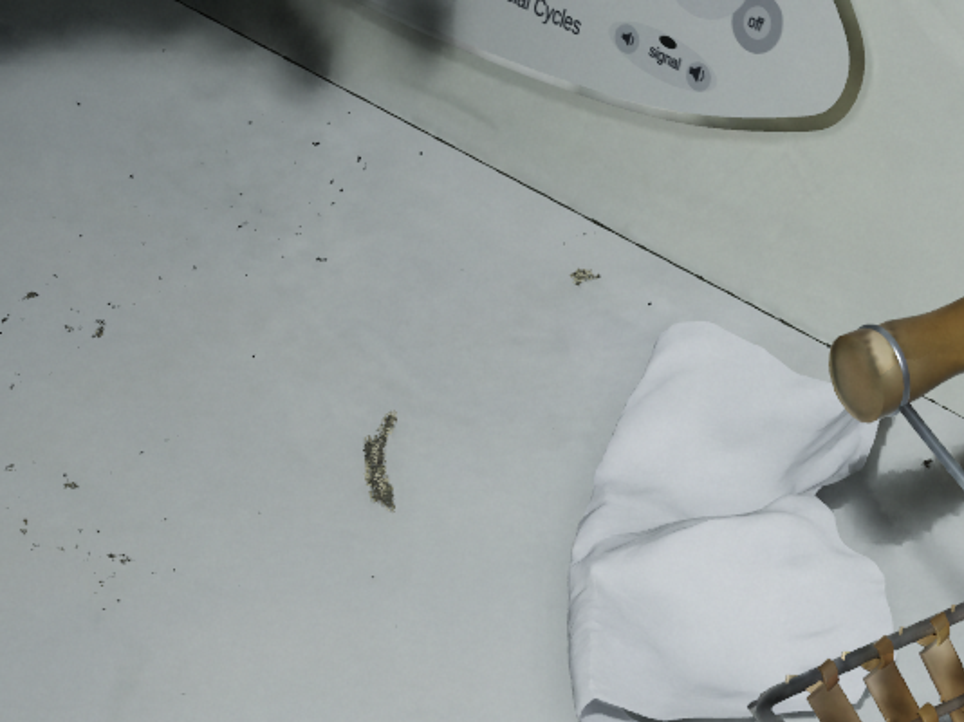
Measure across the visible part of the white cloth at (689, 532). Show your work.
Physical size ~ 7.3 cm
Endpoints: (572, 541), (835, 523)
Apparent size = sqrt((835 - 572)**2 + (541 - 523)**2) = 264 px
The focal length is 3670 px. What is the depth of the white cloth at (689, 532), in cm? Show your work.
Depth = focal length * physical size / apparent size = 3670 * 7.3 / 264 = 101.5 cm
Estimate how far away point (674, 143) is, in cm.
110.9
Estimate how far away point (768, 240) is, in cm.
109.3
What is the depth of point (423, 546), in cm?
101.1
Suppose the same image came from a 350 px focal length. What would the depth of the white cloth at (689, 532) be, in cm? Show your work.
Depth = focal length * physical size / apparent size = 350 * 7.3 / 264 = 9.7 cm
